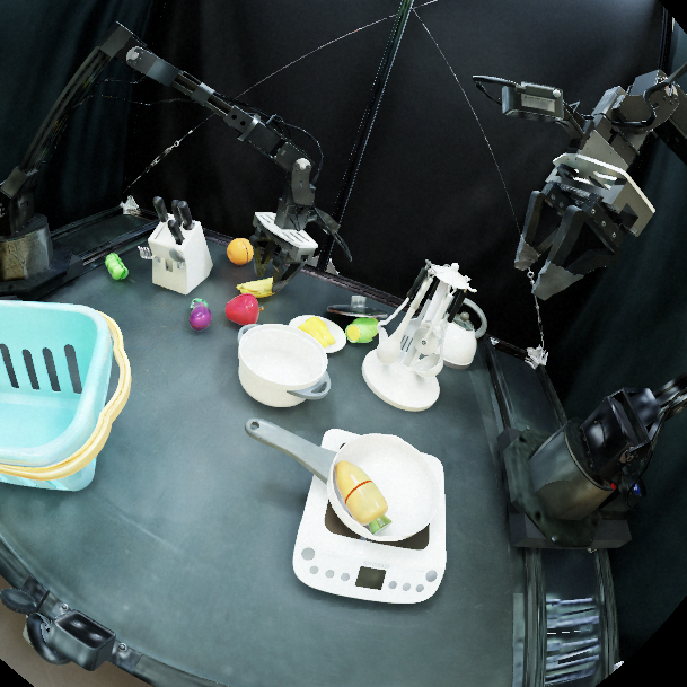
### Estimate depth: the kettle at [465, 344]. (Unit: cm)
Approximately 59.2 centimeters

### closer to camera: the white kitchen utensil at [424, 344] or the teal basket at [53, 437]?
The teal basket

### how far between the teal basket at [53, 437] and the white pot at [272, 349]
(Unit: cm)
Approximately 32.4 centimeters

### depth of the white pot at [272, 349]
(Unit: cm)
Approximately 46.5 centimeters

